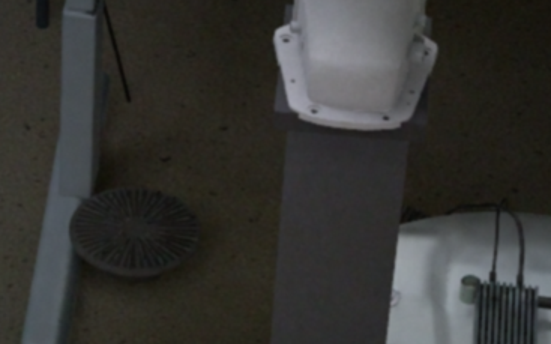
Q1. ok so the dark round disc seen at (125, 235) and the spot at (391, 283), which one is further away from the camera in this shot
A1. Looks like the dark round disc seen at (125, 235).

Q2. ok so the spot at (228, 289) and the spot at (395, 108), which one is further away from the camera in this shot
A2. Looks like the spot at (228, 289).

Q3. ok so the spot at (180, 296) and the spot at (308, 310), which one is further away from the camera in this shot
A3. Looks like the spot at (180, 296).

